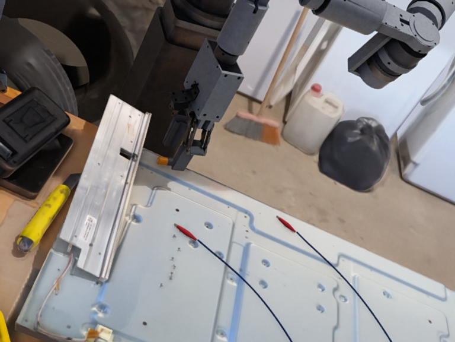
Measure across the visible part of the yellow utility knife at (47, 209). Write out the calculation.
Physical size ≈ 2.5 cm
Opposite edges: (41, 206), (56, 215)
Apparent size = √((56 − 41)² + (215 − 206)²) = 17 px
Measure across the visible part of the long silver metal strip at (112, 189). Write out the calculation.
Physical size ≈ 8.6 cm
Opposite edges: (79, 180), (130, 194)
Apparent size = √((130 − 79)² + (194 − 180)²) = 53 px
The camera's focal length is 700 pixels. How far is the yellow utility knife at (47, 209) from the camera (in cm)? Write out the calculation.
Depth = focal length × physical size / apparent size = 700 × 2.5 / 17 = 102.9 cm
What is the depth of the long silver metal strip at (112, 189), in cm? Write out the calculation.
Depth = focal length × physical size / apparent size = 700 × 8.6 / 53 = 113.6 cm
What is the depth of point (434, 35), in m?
1.125
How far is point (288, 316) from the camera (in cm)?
107.2
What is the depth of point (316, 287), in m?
1.147
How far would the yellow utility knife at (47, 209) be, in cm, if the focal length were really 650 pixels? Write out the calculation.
Depth = focal length × physical size / apparent size = 650 × 2.5 / 17 = 95.6 cm
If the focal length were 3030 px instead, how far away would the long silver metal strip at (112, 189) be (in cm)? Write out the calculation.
Depth = focal length × physical size / apparent size = 3030 × 8.6 / 53 = 491.7 cm
